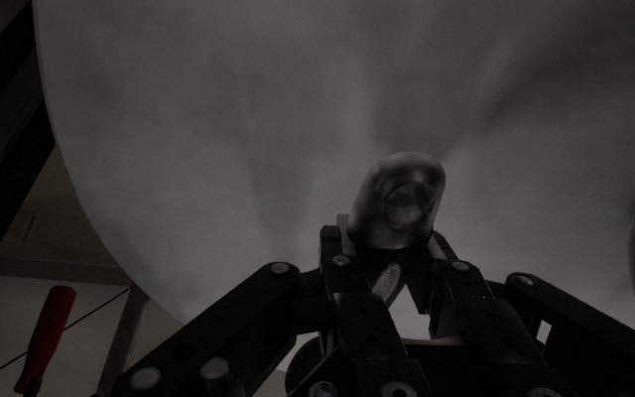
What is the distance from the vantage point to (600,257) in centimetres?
27.1

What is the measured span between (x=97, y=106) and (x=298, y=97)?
0.295 feet

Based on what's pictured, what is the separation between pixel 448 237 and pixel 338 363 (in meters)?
0.188

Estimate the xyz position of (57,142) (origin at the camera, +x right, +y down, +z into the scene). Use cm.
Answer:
(-12.8, -2.8, 20.3)

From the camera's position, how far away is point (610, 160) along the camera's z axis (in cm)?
19.7

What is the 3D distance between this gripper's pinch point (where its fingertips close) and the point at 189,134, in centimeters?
9.9

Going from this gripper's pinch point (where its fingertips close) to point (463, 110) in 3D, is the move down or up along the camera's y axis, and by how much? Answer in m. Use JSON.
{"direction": "up", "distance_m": 0.053}

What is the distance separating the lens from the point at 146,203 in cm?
24.3

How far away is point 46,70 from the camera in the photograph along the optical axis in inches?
6.64

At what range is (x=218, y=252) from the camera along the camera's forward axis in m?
0.287

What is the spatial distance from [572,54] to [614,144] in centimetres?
6.2

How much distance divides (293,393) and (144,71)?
0.460 ft

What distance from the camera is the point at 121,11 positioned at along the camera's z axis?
0.146m

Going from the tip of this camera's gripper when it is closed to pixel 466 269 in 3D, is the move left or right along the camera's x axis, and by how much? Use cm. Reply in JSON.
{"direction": "right", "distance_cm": 2.1}

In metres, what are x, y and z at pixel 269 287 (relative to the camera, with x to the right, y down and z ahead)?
(-0.013, 0.024, 0.110)

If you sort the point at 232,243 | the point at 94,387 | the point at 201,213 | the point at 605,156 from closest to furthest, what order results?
1. the point at 605,156
2. the point at 201,213
3. the point at 232,243
4. the point at 94,387

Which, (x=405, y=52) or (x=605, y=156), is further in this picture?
(x=605, y=156)

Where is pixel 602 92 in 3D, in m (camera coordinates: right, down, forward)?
(0.115, -0.043, 0.166)

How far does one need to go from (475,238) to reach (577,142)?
0.089 m

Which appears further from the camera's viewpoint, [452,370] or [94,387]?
[94,387]

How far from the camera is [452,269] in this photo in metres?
0.124

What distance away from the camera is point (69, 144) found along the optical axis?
20.4cm

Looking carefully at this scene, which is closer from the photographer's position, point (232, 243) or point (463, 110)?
point (463, 110)

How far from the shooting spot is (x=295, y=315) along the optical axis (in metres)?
0.117

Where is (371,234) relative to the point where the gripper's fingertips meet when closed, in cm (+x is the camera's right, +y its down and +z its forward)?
(-0.7, -0.4, -3.9)

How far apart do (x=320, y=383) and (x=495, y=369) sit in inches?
1.32

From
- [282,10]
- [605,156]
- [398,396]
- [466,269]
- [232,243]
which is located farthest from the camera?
[232,243]
